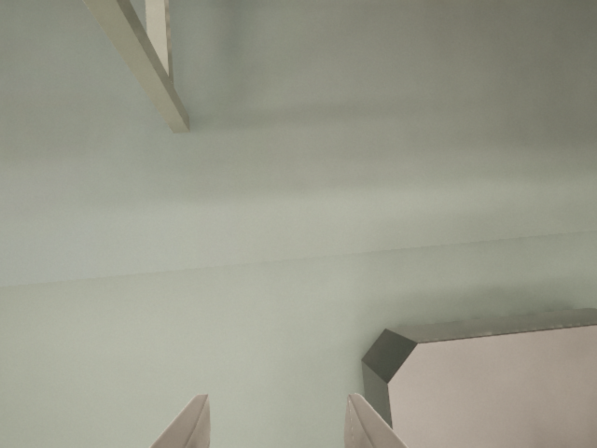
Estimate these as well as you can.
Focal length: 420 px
Range to pixel (322, 260)? [inches] Number only.
=> 38.2
How far back from the lens is pixel (265, 436)? [inches] Number only.
=> 36.0
If you measured from the camera, would pixel (355, 344) or pixel (522, 326) be closer?
=> pixel (522, 326)
Find the depth of pixel (141, 385). [inches] Number only.
=> 35.9
the camera and pixel (488, 263) more than 78 in apart? (yes/no)
=> No
Give the 3D distance separating pixel (265, 436) and pixel (410, 277). [inches] Number only.
=> 19.0
Depth reading at pixel (410, 277)? [inches] Number only.
=> 38.6
